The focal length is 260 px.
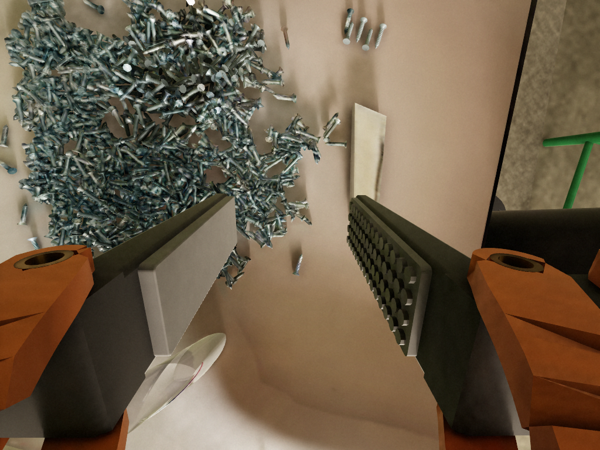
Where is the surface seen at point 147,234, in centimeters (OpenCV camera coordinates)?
(-3.4, 0.2, 5.8)

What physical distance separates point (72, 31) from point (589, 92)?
1640 mm

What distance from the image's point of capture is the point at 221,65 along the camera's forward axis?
232 millimetres

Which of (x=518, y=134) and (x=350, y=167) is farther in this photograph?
(x=518, y=134)

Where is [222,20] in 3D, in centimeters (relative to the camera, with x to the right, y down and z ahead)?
(-6.8, -18.0, 23.0)

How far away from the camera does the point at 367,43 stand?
9.33 inches

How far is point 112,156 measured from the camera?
0.755 feet

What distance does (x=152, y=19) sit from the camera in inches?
8.77

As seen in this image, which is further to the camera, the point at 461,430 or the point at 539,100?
the point at 539,100

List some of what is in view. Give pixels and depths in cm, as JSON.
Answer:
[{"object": "green stool", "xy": [593, 137], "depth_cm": 88.6}, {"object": "cream rectangular bar", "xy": [368, 161], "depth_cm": 22.7}]

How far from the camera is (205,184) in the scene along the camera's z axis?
0.233m

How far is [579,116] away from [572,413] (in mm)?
1590

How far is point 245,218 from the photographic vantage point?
23.7cm

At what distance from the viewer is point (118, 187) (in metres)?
0.234

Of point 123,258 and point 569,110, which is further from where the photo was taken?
point 569,110

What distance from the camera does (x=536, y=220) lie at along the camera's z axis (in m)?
0.254

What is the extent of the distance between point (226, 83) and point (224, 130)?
0.042 metres

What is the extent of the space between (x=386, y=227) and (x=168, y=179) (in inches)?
8.58
